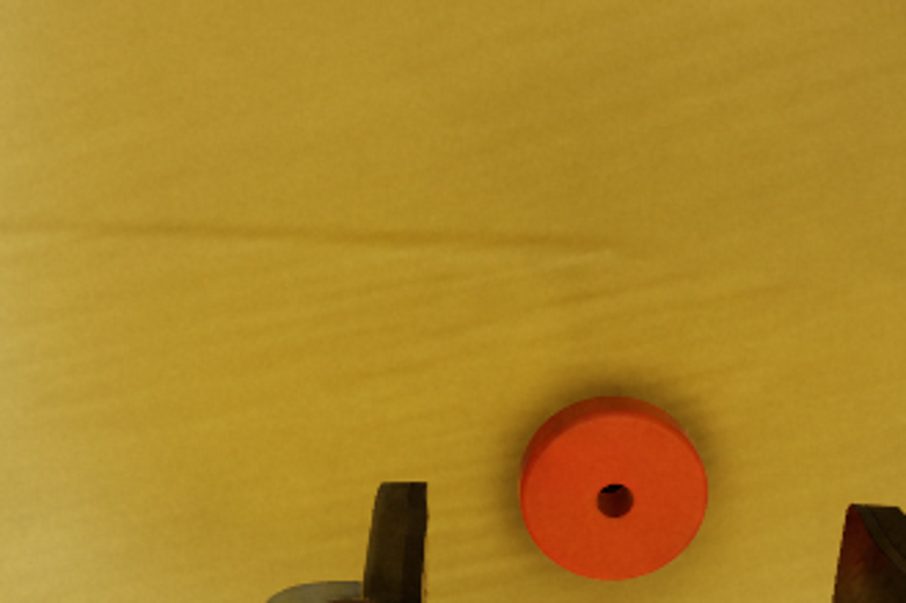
1. Let me know the depth of the red disc near (601, 439). Use metres. Digits only.
0.211
2. Is the red disc near (601, 439) more than 0.084 m in width?
nope
